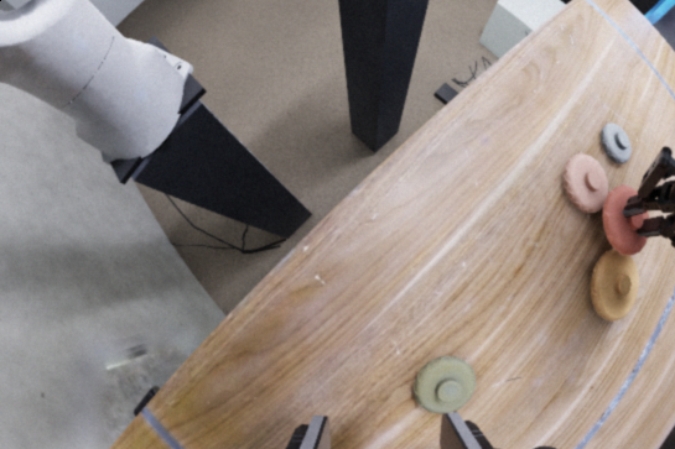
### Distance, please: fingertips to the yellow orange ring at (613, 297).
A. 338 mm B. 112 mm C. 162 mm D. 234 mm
A

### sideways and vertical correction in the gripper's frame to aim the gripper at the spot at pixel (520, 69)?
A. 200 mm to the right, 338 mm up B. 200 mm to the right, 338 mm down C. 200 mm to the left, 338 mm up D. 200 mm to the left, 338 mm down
A

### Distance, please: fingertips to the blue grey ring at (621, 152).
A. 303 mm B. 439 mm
B

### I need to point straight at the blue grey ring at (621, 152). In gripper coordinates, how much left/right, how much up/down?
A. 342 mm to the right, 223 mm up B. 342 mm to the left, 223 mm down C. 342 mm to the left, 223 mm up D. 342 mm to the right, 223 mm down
A

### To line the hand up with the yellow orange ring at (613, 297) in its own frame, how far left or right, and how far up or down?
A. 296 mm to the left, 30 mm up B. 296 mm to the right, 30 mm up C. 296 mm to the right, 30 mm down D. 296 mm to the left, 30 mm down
B

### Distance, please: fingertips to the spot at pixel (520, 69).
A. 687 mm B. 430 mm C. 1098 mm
B

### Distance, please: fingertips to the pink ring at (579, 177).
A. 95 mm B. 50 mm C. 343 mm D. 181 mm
C

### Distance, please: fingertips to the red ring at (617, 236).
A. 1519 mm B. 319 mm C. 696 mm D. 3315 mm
B

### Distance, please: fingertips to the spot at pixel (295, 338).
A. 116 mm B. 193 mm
B

